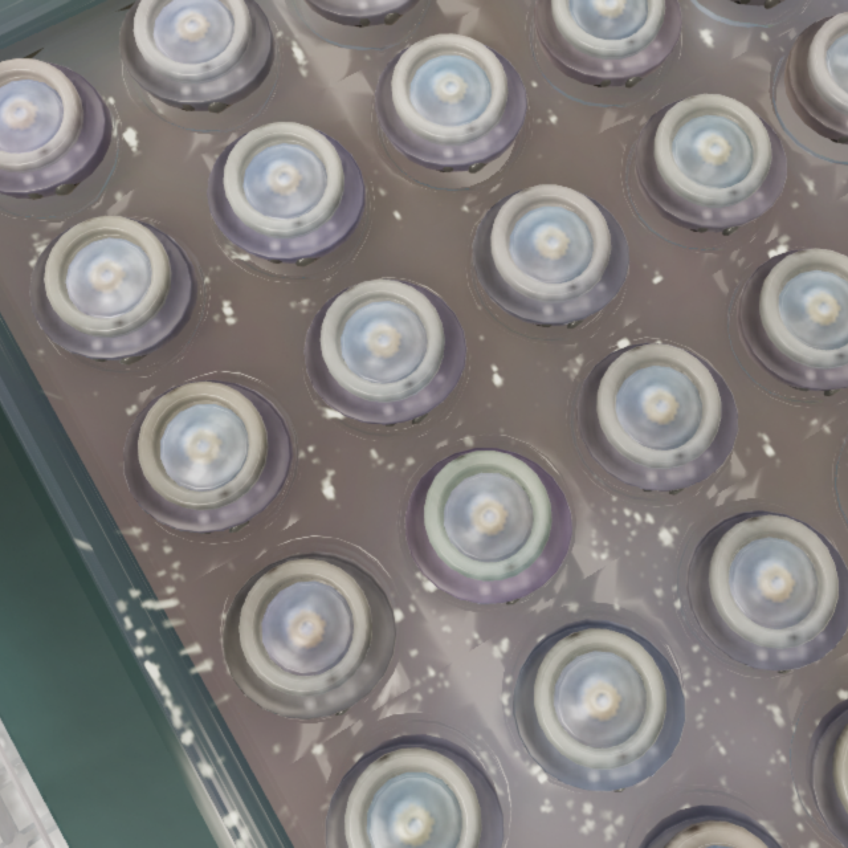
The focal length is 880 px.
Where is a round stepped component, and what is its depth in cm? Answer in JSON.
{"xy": [182, 481], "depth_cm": 20.6}
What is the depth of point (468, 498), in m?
0.206
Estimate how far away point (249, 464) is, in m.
0.205
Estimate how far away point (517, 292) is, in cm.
21.8
